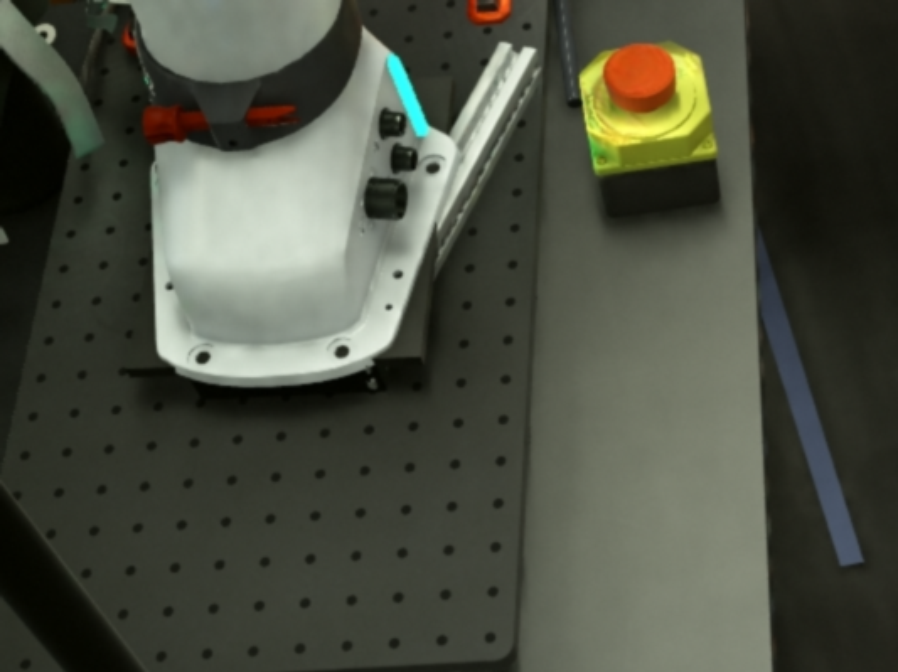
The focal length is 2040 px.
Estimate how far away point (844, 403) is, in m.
2.16
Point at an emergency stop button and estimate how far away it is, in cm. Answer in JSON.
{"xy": [647, 113], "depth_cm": 115.2}
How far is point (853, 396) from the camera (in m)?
2.16
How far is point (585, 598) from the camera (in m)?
1.08
